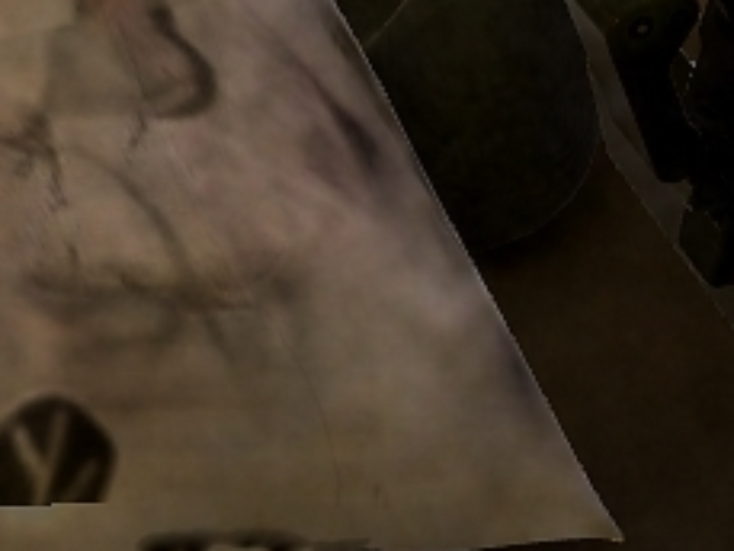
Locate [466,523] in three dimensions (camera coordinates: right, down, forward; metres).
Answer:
(0.027, 0.067, 0.493)

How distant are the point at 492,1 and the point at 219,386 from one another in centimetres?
18.2

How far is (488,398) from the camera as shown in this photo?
0.489m

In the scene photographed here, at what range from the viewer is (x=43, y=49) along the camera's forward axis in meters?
0.464

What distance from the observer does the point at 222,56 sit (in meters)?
0.494

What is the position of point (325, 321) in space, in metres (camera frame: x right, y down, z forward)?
(-0.010, 0.012, 0.468)

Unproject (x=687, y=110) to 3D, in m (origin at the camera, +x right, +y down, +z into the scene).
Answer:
(0.078, -0.040, 0.437)

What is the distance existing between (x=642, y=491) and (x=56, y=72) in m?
0.218

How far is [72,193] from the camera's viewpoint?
1.474 feet

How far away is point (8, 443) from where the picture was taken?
0.437m

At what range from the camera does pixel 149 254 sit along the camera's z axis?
0.452m

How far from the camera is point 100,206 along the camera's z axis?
1.481 feet

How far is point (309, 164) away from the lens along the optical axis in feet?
1.611

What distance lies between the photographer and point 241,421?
1.501 feet
